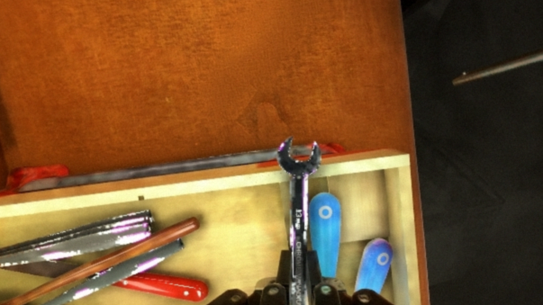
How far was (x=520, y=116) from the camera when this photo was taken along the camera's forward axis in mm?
731

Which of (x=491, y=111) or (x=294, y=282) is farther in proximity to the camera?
(x=491, y=111)

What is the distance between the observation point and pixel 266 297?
125 mm

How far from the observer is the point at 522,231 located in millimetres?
782

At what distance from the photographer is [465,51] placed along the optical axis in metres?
0.711

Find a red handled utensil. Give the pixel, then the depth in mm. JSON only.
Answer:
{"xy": [170, 289], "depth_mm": 222}

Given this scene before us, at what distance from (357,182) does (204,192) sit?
0.406ft

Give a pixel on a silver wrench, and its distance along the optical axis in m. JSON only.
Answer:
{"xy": [301, 206], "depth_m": 0.164}

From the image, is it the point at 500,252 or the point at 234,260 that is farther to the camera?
the point at 500,252

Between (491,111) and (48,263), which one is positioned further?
(491,111)

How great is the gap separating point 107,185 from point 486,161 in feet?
3.176

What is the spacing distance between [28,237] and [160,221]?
0.367ft

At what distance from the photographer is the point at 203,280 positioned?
22.9cm

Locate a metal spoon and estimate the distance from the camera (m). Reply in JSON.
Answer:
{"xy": [38, 253], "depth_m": 0.213}

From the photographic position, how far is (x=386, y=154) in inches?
6.92

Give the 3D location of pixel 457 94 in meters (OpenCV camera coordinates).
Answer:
(0.564, -0.176, 0.729)

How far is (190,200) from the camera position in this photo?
221 mm

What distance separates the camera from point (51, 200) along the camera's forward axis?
7.59 inches

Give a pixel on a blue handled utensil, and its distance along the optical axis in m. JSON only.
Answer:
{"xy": [329, 208], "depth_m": 0.192}

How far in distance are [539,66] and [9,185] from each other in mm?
1235

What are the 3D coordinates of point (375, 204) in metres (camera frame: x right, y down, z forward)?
(0.084, 0.042, 0.202)
